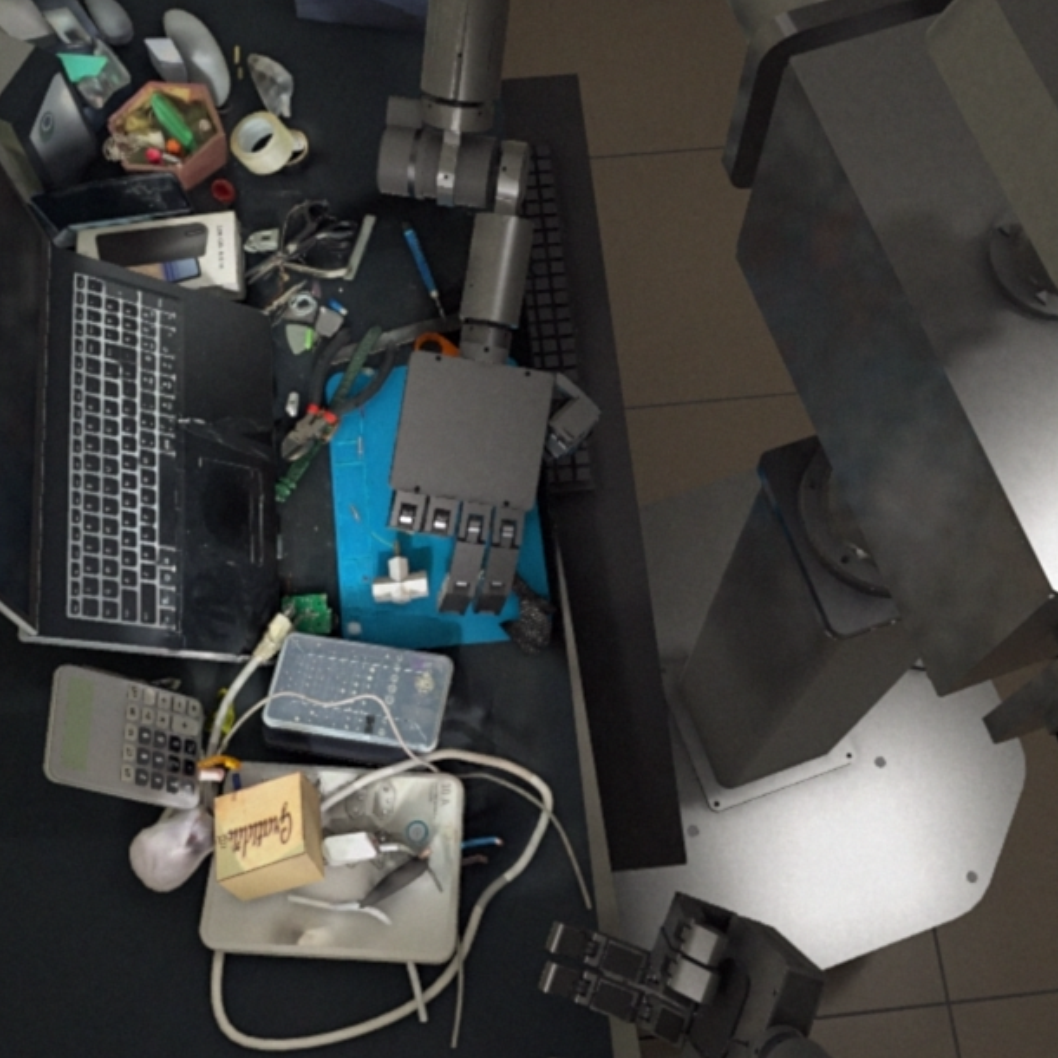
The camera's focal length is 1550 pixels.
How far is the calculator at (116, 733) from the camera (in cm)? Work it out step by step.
Actual span: about 14.2 cm
Edge pixels: (48, 718), (201, 752)
Apparent span = sqrt((201 - 48)^2 + (752 - 718)^2) = 157 px
Distance from the camera = focal length * actual span / apparent span = 1550 * 14.2 / 157 = 140.2 cm
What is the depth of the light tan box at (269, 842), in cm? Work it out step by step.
Actual span: about 9.3 cm
Edge pixels: (254, 785), (282, 891)
Apparent span = sqrt((282 - 254)^2 + (891 - 785)^2) = 110 px
Distance from the camera = focal length * actual span / apparent span = 1550 * 9.3 / 110 = 131.0 cm
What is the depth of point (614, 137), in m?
2.554
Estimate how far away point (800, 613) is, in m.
1.198
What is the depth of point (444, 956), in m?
1.330
